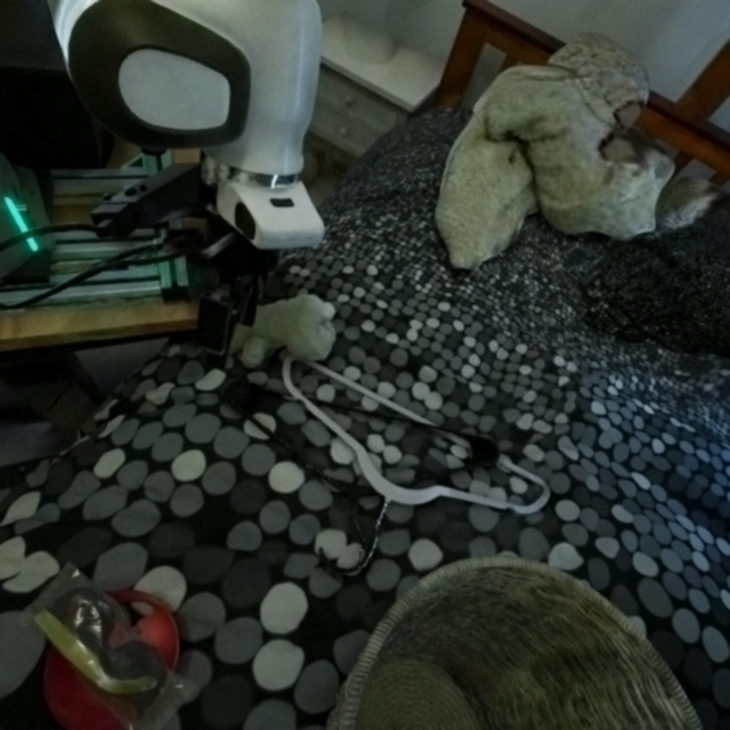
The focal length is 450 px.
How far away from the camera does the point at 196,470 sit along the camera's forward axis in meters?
0.58

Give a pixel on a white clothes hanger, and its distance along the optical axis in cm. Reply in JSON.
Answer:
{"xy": [407, 495], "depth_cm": 61.1}

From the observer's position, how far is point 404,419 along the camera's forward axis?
0.67 m

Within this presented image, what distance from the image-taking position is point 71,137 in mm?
676

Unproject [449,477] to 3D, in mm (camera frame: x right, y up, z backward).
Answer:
(122, -162, -647)

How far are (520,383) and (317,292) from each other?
0.37m

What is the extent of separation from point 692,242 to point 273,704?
107.8cm

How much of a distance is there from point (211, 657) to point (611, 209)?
3.126 ft

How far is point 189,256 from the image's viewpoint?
2.369 feet

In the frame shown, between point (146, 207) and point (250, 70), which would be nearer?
point (250, 70)

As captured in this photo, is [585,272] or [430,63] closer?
[585,272]

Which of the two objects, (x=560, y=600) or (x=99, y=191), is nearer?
(x=560, y=600)

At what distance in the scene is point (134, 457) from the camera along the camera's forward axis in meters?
0.58

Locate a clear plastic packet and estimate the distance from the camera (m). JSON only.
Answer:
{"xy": [124, 676], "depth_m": 0.403}

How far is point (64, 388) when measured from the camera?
0.77m

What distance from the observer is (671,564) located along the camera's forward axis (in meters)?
0.64

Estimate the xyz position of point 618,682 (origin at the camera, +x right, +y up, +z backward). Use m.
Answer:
(0.217, -0.272, -0.385)

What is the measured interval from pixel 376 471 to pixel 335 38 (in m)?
1.29

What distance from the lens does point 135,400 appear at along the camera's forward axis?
26.75 inches

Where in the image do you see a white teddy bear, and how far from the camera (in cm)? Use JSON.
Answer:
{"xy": [317, 335], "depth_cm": 65.1}
